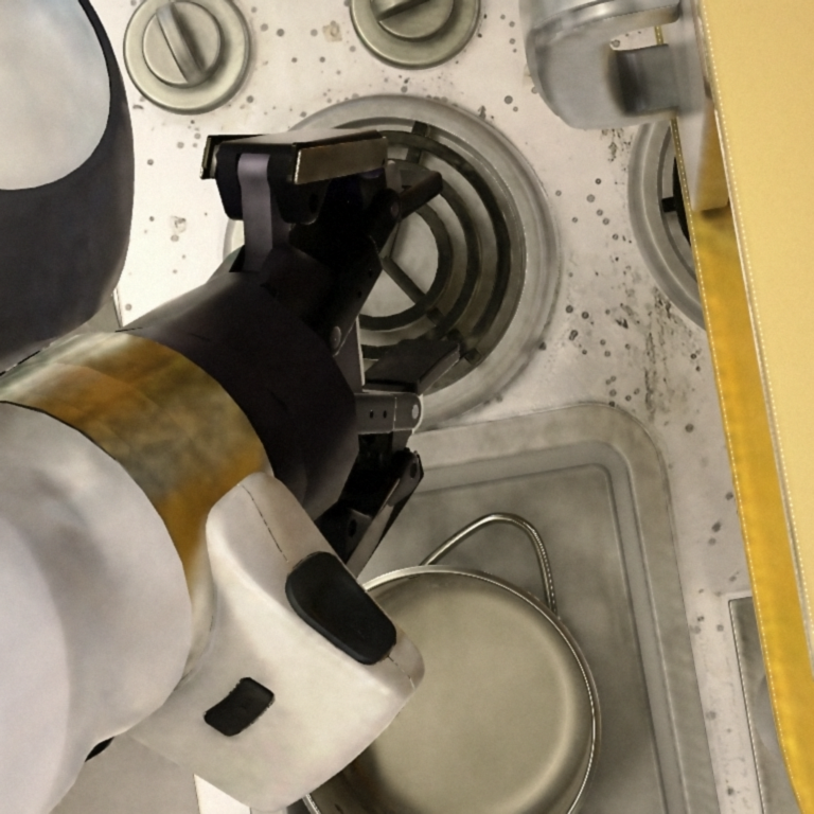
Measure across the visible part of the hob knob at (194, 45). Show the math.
True size ≈ 3.4 cm
Endpoints: (142, 45), (224, 45)
Size in pixels = 224 − 142 = 82 px
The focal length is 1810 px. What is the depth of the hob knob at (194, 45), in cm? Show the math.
Depth = focal length × true size / size in pixels = 1810 × 3.4 / 82 = 75.0 cm
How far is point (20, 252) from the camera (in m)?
0.30
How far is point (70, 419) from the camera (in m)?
0.41
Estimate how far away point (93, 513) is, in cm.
39.6
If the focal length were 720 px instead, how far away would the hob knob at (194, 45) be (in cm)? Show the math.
Depth = focal length × true size / size in pixels = 720 × 3.4 / 82 = 29.9 cm
